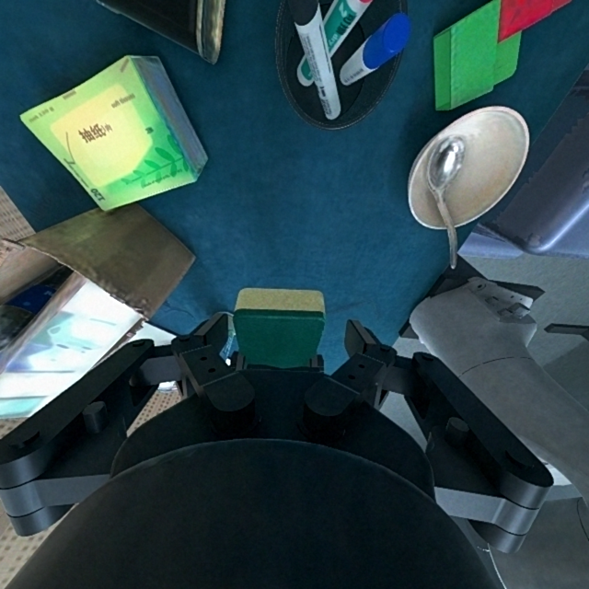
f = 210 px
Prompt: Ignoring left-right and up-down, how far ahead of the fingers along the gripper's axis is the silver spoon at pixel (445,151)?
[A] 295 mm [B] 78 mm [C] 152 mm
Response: C

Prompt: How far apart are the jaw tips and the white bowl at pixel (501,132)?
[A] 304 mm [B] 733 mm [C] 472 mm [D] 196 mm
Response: A

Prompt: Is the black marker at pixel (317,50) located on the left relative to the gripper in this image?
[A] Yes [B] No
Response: B

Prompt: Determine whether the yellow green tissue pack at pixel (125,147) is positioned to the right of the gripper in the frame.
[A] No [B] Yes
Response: A

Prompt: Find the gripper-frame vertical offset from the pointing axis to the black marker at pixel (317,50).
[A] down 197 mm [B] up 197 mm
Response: B

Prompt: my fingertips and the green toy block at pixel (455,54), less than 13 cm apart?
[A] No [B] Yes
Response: A

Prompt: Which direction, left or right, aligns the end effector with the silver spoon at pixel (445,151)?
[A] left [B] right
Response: B

